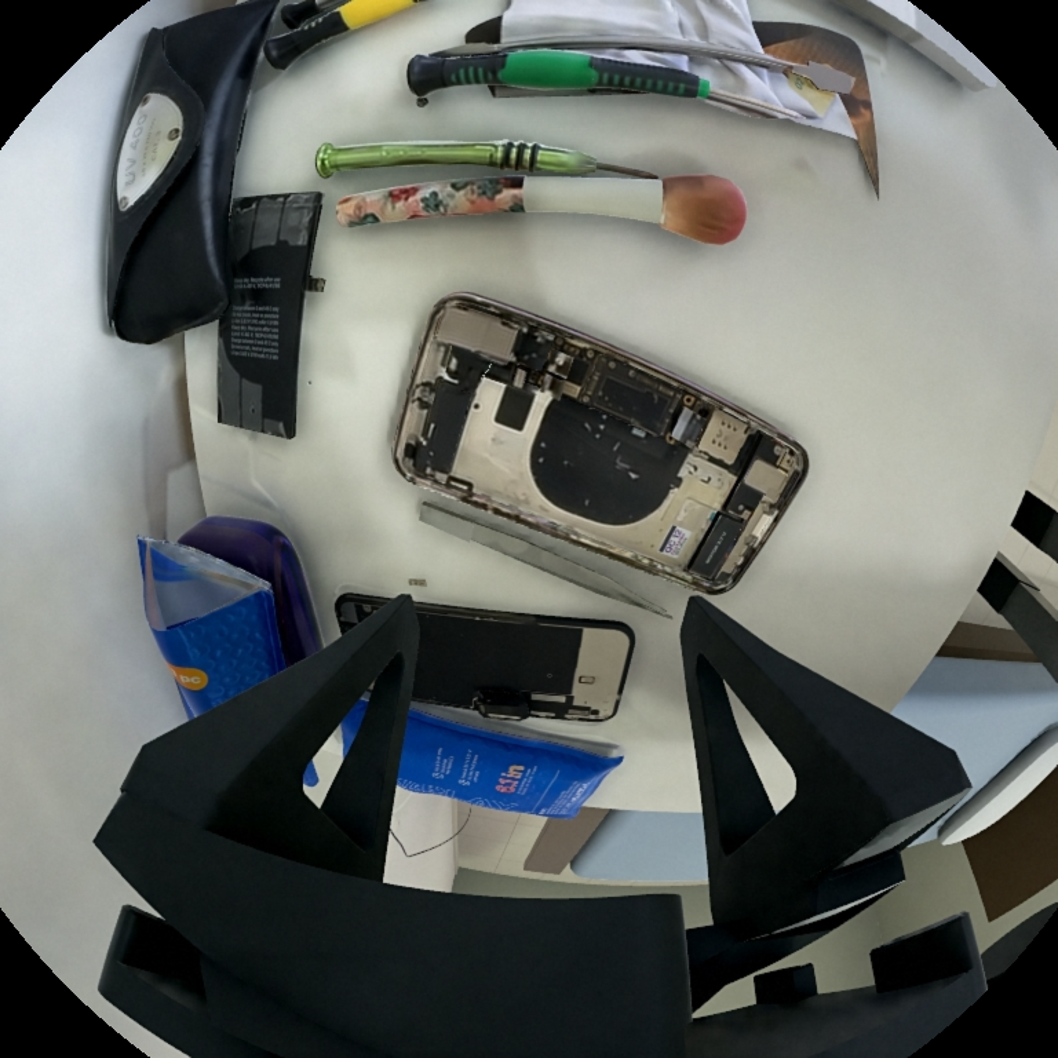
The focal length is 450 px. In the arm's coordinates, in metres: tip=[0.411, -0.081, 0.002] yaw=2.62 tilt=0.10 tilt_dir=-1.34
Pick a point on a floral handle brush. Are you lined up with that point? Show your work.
Floral handle brush: at (722, 215)
Where the gripper would land: (561, 501)
Offset right in the picture ≈ 0.047 m
Offset up in the picture ≈ 0.104 m
Picture right, in the arm's axes = (cos(yaw), sin(yaw)) = (cos(2.62), sin(2.62)) = (-0.867, 0.498)
Picture up, in the arm's axes = (-sin(yaw), cos(yaw)) = (-0.498, -0.867)
Move = offset right × picture right + offset up × picture up = 0.047 × (-0.867, 0.498) + 0.104 × (-0.498, -0.867) = (-0.093, -0.067) m
New position = tip + move = (0.411, -0.081) + (-0.093, -0.067) = (0.318, -0.148) m
Distance to move = √((-0.093)² + (-0.067)²) = 0.115 m
Lined up (within 0.02 m)? 0.115 ≥ 0.02, so no
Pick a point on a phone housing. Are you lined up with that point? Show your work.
Phone housing: at (456, 440)
Where the gripper would land: (561, 501)
Offset right in the picture ≈ -0.039 m
Offset up in the picture ≈ 0.025 m
Picture right, in the arm's axes = (cos(yaw), sin(yaw)) = (cos(2.62), sin(2.62)) = (-0.867, 0.498)
Picture up, in the arm's axes = (-sin(yaw), cos(yaw)) = (-0.498, -0.867)
Move = offset right × picture right + offset up × picture up = -0.039 × (-0.867, 0.498) + 0.025 × (-0.498, -0.867) = (0.021, -0.041) m
New position = tip + move = (0.411, -0.081) + (0.021, -0.041) = (0.432, -0.122) m
Distance to move = √(0.021² + (-0.041)²) = 0.046 m
Lined up (within 0.02 m)? 0.046 ≥ 0.02, so no
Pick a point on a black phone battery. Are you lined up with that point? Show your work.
Black phone battery: at (269, 299)
Where the gripper would land: (561, 501)
Offset right in the picture ≈ -0.111 m
Offset up in the picture ≈ 0.087 m
Picture right, in the arm's axes = (cos(yaw), sin(yaw)) = (cos(2.62), sin(2.62)) = (-0.867, 0.498)
Picture up, in the arm's axes = (-sin(yaw), cos(yaw)) = (-0.498, -0.867)
Move = offset right × picture right + offset up × picture up = -0.111 × (-0.867, 0.498) + 0.087 × (-0.498, -0.867) = (0.053, -0.131) m
New position = tip + move = (0.411, -0.081) + (0.053, -0.131) = (0.464, -0.212) m
Distance to move = √(0.053² + (-0.131)²) = 0.141 m
Lined up (within 0.02 m)? 0.141 ≥ 0.02, so no
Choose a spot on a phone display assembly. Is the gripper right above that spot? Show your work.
Phone display assembly: at (510, 677)
Where the gripper would land: (561, 501)
Offset right in the picture ≈ -0.024 m
Offset up in the picture ≈ -0.097 m
Picture right, in the arm's axes = (cos(yaw), sin(yaw)) = (cos(2.62), sin(2.62)) = (-0.867, 0.498)
Picture up, in the arm's axes = (-sin(yaw), cos(yaw)) = (-0.498, -0.867)
Move = offset right × picture right + offset up × picture up = -0.024 × (-0.867, 0.498) + (-0.097) × (-0.498, -0.867) = (0.069, 0.072) m
New position = tip + move = (0.411, -0.081) + (0.069, 0.072) = (0.480, -0.009) m
Distance to move = √(0.069² + 0.072²) = 0.100 m
Lined up (within 0.02 m)? 0.100 ≥ 0.02, so no
